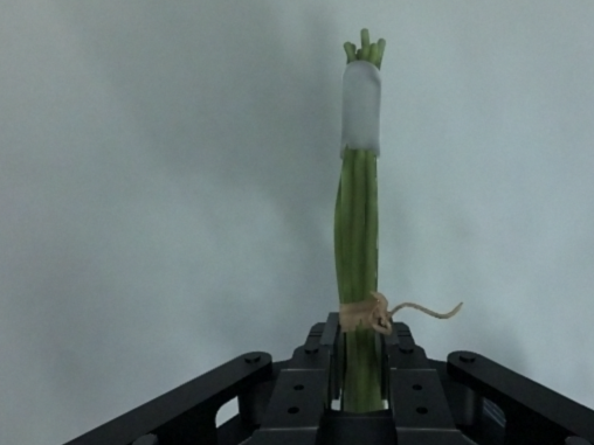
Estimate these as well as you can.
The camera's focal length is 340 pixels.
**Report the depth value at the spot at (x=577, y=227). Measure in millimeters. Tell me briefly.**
The spot at (x=577, y=227) sits 281 millimeters from the camera.

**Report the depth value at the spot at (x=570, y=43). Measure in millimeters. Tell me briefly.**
The spot at (x=570, y=43) sits 264 millimeters from the camera.

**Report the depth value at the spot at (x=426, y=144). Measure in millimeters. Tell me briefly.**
The spot at (x=426, y=144) sits 262 millimeters from the camera.

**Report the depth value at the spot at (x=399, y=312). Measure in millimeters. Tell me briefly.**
The spot at (x=399, y=312) sits 273 millimeters from the camera.

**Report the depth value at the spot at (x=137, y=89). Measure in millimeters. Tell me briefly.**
The spot at (x=137, y=89) sits 243 millimeters from the camera.

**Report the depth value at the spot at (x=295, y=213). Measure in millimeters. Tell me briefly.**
The spot at (x=295, y=213) sits 258 millimeters from the camera.

